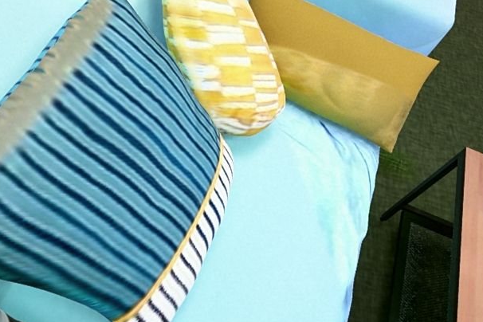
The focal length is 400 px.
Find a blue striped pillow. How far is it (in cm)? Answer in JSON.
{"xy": [123, 172], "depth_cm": 55.7}
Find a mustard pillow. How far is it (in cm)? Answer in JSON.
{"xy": [383, 74], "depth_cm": 95.5}
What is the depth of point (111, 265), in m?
0.554
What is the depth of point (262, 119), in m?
0.847
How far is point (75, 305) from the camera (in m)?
0.722
